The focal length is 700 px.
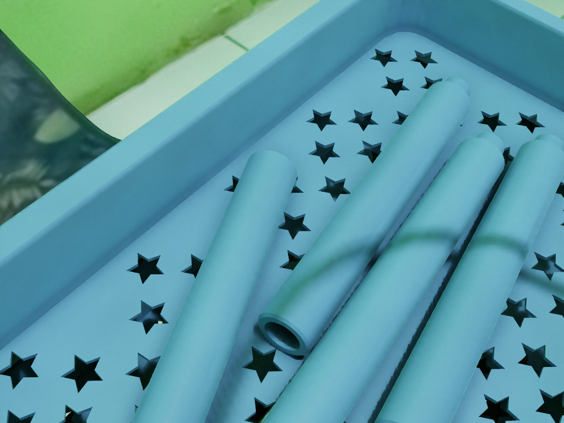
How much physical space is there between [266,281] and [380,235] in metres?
0.041

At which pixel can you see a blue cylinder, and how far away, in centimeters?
(196, 377), 19.5 centimeters

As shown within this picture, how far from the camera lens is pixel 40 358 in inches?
8.43

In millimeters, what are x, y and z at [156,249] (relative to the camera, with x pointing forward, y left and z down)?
(242, 43, 13)

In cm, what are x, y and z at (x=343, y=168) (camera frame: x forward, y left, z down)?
(27.1, -2.4, -1.7)

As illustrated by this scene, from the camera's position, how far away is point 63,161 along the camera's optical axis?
717 mm

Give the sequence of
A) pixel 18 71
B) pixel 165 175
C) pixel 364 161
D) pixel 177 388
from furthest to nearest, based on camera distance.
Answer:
1. pixel 18 71
2. pixel 364 161
3. pixel 165 175
4. pixel 177 388

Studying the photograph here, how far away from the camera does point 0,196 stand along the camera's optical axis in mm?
695

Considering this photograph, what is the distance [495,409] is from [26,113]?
61.9 centimetres

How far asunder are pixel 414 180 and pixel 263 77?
6.6cm

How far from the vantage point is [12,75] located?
2.493ft

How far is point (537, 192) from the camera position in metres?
0.246

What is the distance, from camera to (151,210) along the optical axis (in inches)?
9.61

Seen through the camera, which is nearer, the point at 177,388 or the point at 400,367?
the point at 177,388

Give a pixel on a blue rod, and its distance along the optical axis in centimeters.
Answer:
(451,345), 20.6 centimeters

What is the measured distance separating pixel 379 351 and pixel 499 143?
102mm

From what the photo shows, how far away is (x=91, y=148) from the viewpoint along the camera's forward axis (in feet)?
2.362

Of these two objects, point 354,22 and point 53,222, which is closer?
point 53,222

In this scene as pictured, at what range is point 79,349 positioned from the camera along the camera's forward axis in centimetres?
21.7
